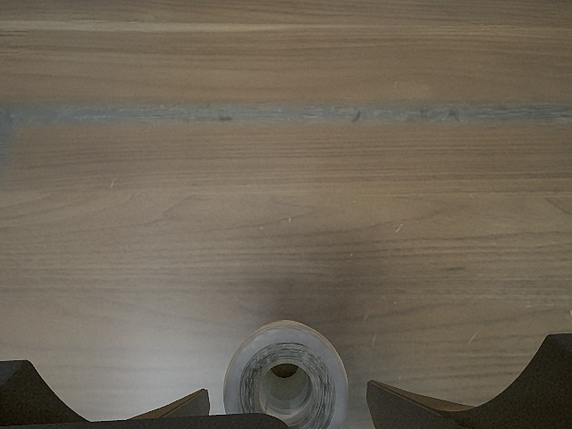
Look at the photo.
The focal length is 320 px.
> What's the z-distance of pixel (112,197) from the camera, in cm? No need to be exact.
25 cm
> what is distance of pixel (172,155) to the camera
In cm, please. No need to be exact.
26 cm
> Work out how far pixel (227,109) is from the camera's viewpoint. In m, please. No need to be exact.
0.28 m
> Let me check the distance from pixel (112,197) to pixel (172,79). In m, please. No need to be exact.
0.12 m
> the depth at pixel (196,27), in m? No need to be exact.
0.31 m
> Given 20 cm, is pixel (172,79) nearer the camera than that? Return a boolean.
false
